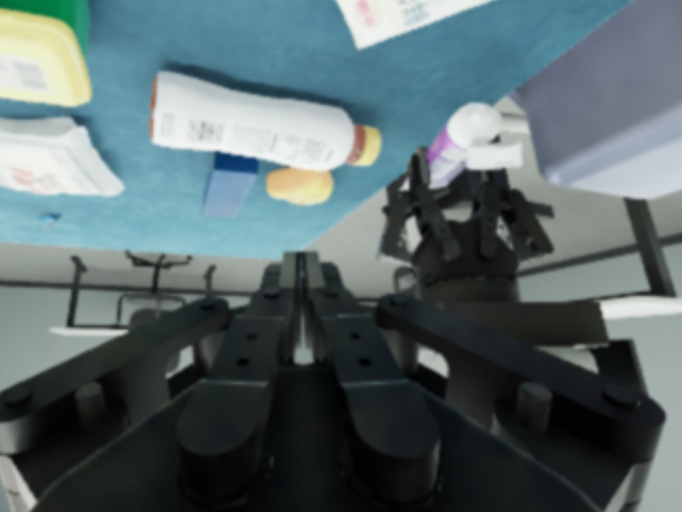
### distance from camera to the white bottle located at 185,110? Answer in a sentence.
It's about 29.1 centimeters away.

### From where this photo was taken, how far away is the spot at 246,403? Answer in a sentence.
That's 6.2 centimeters.

### I'd like the distance from the camera to the spot at 80,378. Answer in a sentence.
It's about 7.4 centimeters away.

### What's the depth of the spot at 158,364 in this frame? Answer in a sentence.
It's roughly 8.8 centimeters from the lens.

### Work out how far the spot at 366,496 is from the camera's viewpoint. Answer in a sentence.
I'd say 5.8 centimeters.

### Please determine how far apart the spot at 510,320 and the white bottle located at 185,110 are. Answer in a sentence.
It comes to 27.6 centimeters.

### Tell me the distance from the viewpoint to the spot at 433,496. Tell me briefly.
Approximately 6.0 centimeters.

